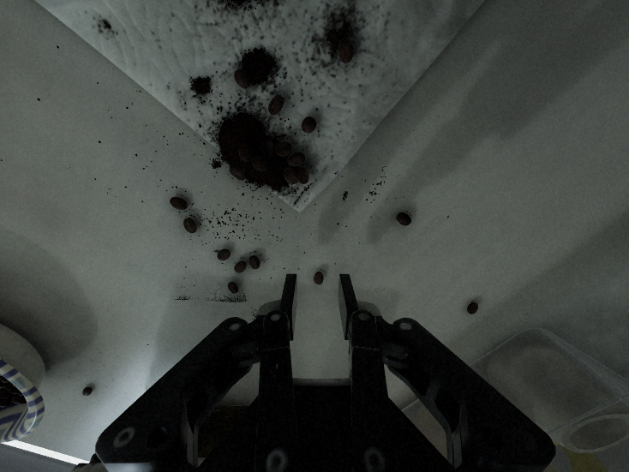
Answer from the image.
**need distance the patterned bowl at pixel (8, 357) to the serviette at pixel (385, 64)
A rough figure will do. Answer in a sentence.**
Going straight from the patterned bowl at pixel (8, 357) to the serviette at pixel (385, 64) covers 34 cm.

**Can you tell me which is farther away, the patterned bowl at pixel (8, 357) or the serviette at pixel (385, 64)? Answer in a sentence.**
From the camera's viewpoint, the farther of the patterned bowl at pixel (8, 357) and the serviette at pixel (385, 64) is the patterned bowl.

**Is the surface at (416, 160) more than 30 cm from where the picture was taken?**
no

